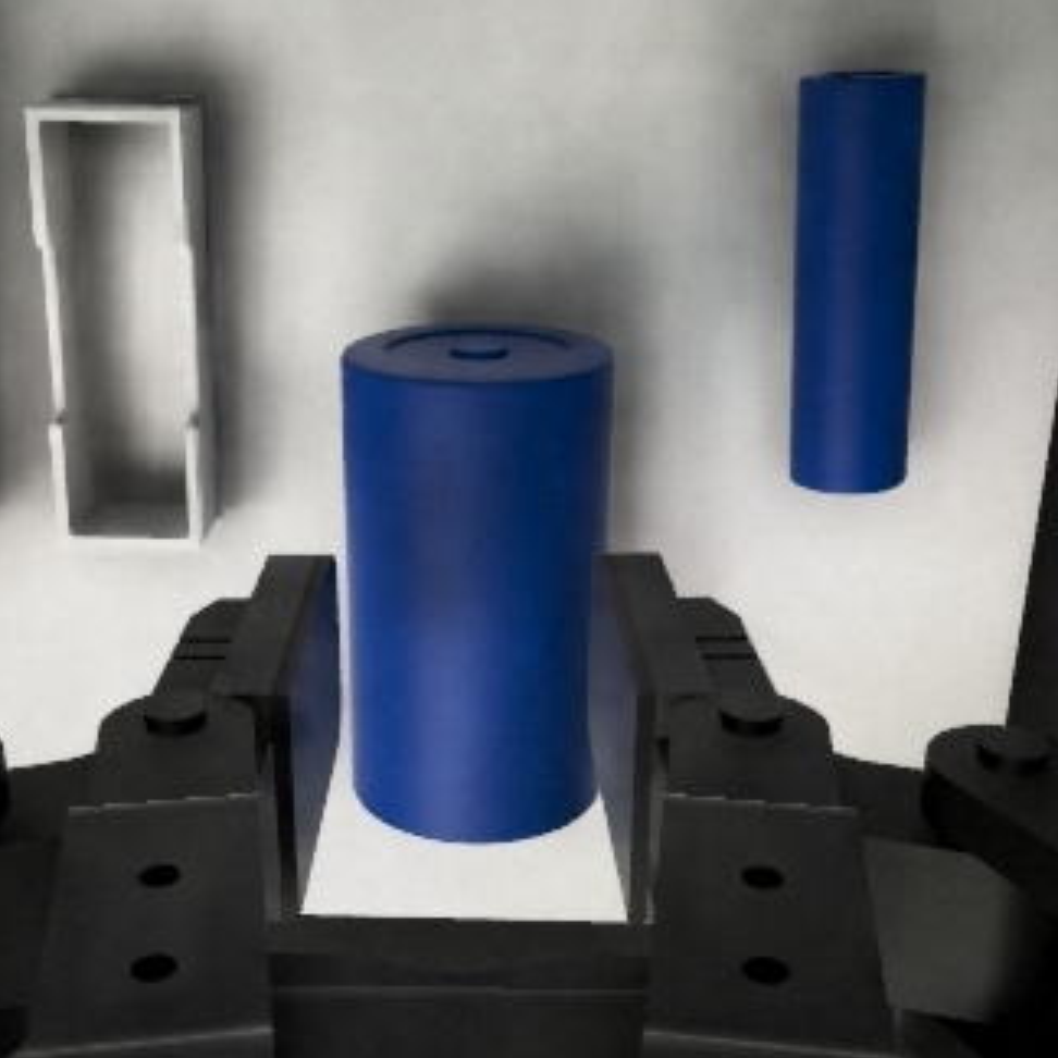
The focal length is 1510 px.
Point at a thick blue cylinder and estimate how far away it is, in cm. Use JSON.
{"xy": [491, 478], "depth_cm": 16.8}
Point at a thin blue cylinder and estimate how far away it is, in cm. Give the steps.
Location: (844, 318)
Edges: (851, 495), (862, 68)
Span in pixels = sqrt((862 - 851)^2 + (495 - 68)^2) = 427 px
Real span: about 5.0 cm
Depth = focal length * real span / span in pixels = 1510 * 5.0 / 427 = 17.7 cm
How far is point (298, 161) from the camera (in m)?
0.188
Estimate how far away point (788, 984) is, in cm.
7.8
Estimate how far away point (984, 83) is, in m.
0.183
